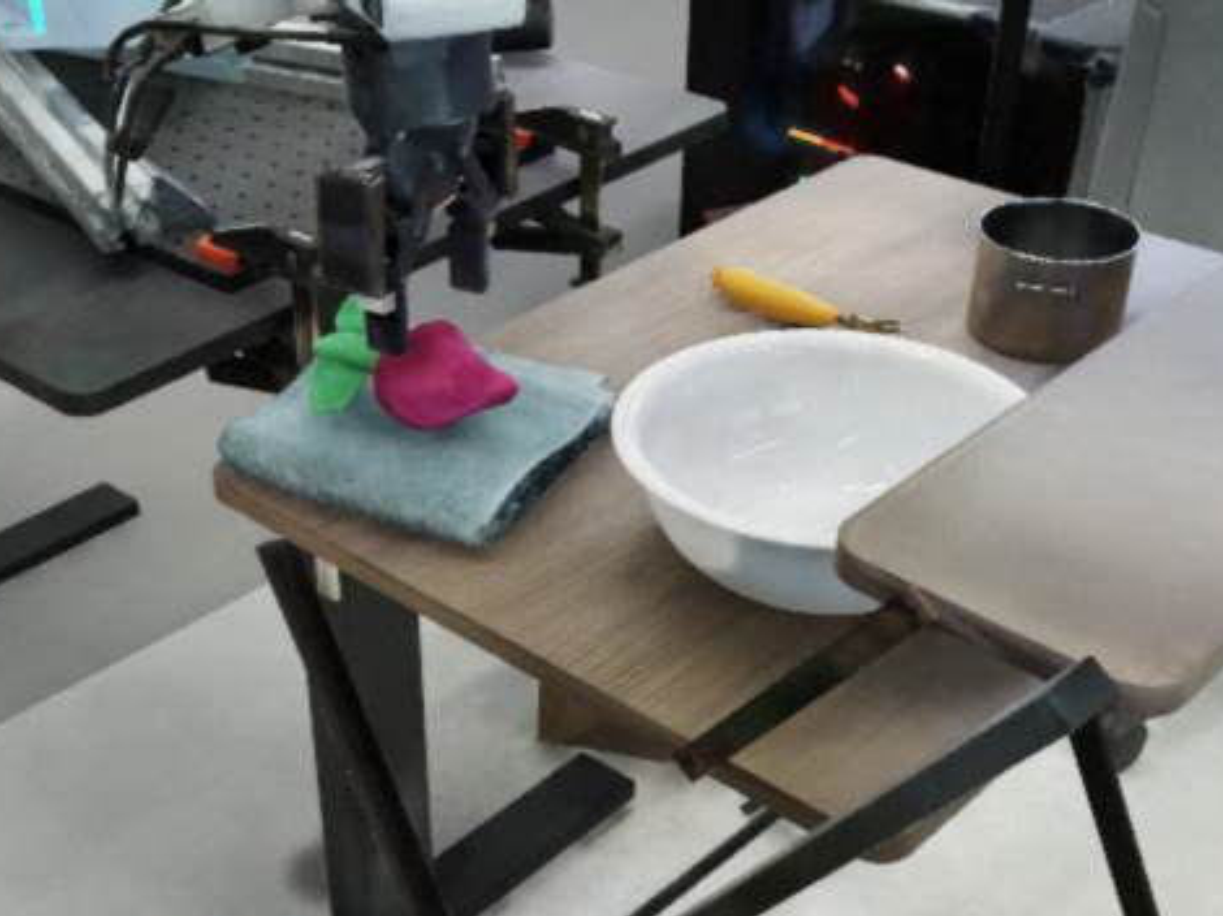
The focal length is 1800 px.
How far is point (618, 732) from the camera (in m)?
1.838
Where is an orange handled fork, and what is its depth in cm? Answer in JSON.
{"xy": [745, 292], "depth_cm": 112.1}
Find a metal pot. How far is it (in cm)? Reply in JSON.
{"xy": [1068, 284], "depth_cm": 102.9}
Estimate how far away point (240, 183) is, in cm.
120.9
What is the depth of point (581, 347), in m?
1.096
